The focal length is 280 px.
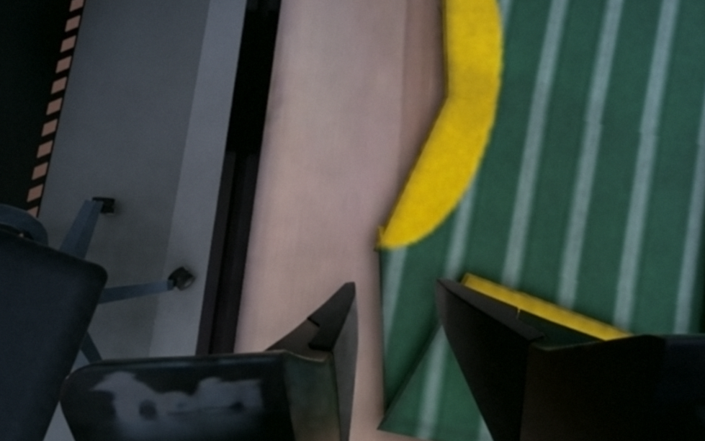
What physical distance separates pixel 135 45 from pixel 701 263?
1.566m

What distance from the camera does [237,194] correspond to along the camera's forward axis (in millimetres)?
143

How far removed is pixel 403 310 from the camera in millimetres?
127

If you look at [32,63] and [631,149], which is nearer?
[631,149]

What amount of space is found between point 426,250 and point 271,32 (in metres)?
0.137

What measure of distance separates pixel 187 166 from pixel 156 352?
0.686 m

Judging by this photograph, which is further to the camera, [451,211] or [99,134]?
[99,134]

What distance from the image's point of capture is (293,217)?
0.447 feet

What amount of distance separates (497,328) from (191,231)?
114.9 cm

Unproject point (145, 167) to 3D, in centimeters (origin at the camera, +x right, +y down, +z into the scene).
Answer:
(-78.8, -20.1, 104.6)

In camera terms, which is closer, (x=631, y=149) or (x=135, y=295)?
(x=631, y=149)

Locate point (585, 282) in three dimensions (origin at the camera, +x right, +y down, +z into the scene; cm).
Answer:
(10.6, 2.8, 12.6)

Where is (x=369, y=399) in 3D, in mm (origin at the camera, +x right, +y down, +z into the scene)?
(8, 84, 129)

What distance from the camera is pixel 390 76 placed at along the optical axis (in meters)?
0.141

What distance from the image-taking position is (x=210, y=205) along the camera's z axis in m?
1.029

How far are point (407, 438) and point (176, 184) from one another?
1166 mm

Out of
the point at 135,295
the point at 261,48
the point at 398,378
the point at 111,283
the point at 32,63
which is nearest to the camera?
the point at 398,378

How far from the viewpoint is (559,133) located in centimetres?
13.2

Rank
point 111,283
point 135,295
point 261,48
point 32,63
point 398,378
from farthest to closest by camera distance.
point 32,63 > point 111,283 > point 135,295 > point 261,48 > point 398,378

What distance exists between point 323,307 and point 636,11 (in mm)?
202

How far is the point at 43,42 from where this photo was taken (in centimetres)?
108.6

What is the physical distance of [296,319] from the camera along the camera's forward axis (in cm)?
13.2

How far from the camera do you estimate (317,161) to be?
0.453ft
